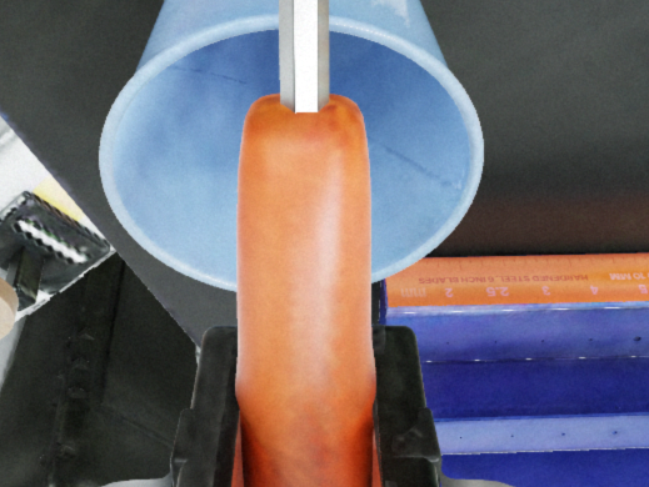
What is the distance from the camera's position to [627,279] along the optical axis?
448 millimetres

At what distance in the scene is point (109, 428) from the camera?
1441 millimetres

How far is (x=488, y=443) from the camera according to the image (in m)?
0.425

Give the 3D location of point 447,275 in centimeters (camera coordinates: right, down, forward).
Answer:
(5.5, 1.4, 45.0)

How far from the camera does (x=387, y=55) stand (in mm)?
299

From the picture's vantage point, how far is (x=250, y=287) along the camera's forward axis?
0.115 m

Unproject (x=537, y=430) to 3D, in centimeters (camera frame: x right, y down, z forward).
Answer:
(8.8, 7.7, 41.9)

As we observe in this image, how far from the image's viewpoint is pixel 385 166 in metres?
0.280

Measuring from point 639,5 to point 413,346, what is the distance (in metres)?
0.270

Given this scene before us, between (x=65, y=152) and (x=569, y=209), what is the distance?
0.219 m

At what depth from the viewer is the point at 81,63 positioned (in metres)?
0.374

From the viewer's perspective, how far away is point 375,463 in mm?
126

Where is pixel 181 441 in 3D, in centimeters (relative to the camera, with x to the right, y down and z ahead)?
(-1.7, 2.4, 12.2)

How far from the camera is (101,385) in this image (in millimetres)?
1461

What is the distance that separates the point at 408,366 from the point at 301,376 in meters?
0.020

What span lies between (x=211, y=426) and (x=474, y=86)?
288 mm
